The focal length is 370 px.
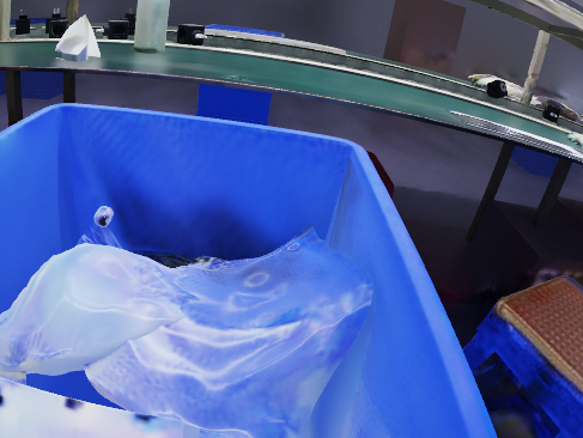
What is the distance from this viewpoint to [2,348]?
272 mm

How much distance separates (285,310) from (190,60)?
0.590 m

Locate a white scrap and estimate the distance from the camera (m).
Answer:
(77, 40), 0.584 m

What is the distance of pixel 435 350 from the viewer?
215mm

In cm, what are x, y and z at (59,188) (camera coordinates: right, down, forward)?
(-37.9, -4.5, 52.4)

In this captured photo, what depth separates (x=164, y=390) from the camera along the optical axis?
0.284m

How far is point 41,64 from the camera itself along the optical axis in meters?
0.562

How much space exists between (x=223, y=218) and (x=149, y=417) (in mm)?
417

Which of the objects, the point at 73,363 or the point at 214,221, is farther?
the point at 214,221

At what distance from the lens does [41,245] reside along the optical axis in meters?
0.484

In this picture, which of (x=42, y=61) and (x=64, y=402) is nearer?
(x=64, y=402)

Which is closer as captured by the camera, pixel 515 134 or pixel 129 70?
pixel 129 70

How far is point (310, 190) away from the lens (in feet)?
1.841

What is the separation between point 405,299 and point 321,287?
0.382 feet

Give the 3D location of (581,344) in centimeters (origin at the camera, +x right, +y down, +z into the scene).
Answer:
(50.5, 22.8, 48.9)

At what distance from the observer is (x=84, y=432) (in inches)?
6.63

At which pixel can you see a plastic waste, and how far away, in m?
(46, 333), 0.271 m

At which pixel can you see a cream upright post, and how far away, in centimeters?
(0, 28), 78.4 centimeters

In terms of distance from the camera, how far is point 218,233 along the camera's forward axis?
59.6 centimetres

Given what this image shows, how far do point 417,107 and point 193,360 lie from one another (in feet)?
1.974
